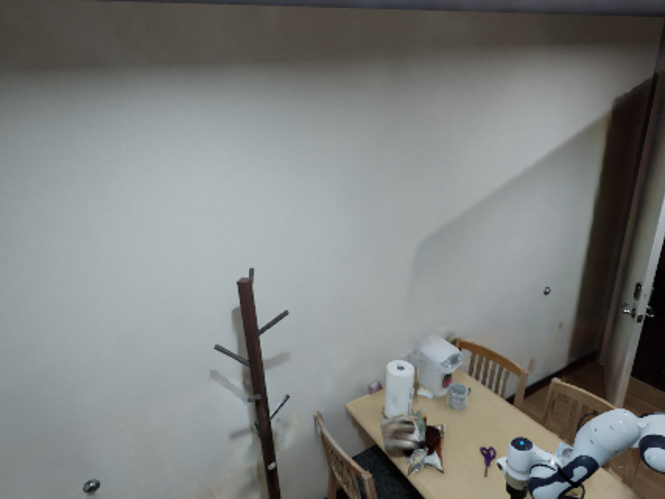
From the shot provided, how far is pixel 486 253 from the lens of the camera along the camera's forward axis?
2.618 meters

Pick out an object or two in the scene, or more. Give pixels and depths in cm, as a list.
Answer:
- snack bag [413,434]: 196.6 cm
- chair [522,382]: 237.5 cm
- door [626,342]: 285.6 cm
- white electric water boiler [439,368]: 226.9 cm
- coat stand [246,307]: 154.2 cm
- paper towel roll [397,407]: 214.8 cm

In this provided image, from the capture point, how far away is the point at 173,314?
1.723m

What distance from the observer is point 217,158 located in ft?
5.345

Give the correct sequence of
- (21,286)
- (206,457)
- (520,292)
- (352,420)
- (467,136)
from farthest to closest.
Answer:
(520,292) → (352,420) → (467,136) → (206,457) → (21,286)

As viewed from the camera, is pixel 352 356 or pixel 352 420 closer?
pixel 352 356

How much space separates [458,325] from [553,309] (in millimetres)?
1013

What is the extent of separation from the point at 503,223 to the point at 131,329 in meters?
2.160

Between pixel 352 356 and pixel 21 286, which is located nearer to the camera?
pixel 21 286

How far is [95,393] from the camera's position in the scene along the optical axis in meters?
1.655

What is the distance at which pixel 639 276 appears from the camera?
9.078 feet

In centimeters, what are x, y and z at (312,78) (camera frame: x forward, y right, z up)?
(173.0, -8.5, 70.9)

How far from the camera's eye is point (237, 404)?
6.606 ft

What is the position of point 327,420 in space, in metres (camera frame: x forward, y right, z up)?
(2.350, -0.027, -0.962)

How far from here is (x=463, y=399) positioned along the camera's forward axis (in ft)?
7.296

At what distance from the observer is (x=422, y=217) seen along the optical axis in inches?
89.13

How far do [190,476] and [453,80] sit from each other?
2.336 m

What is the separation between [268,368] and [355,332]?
511mm
